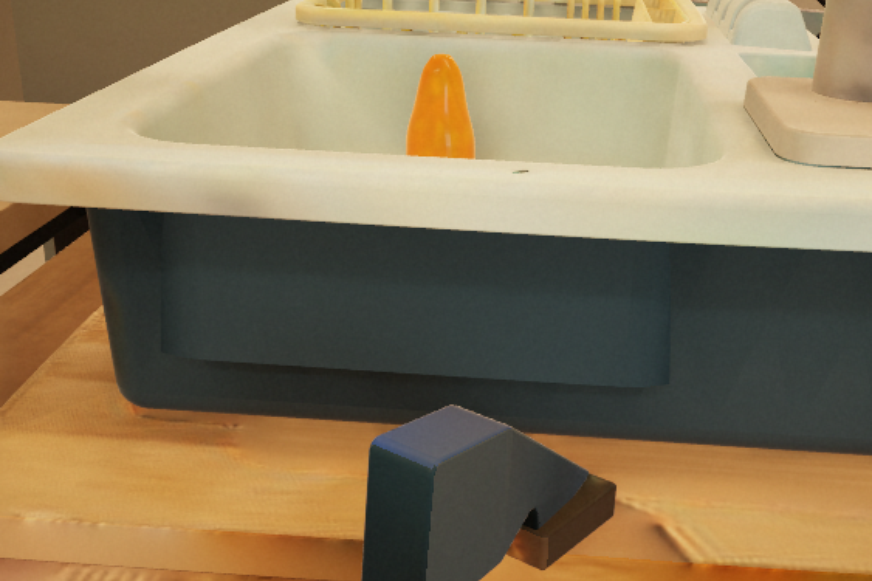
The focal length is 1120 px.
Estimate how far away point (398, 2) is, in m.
0.597
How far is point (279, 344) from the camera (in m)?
0.305
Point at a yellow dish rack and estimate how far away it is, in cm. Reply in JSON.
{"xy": [674, 16], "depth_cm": 53.6}
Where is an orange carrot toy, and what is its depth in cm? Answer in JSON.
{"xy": [446, 101], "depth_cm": 43.8}
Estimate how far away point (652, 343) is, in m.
0.299
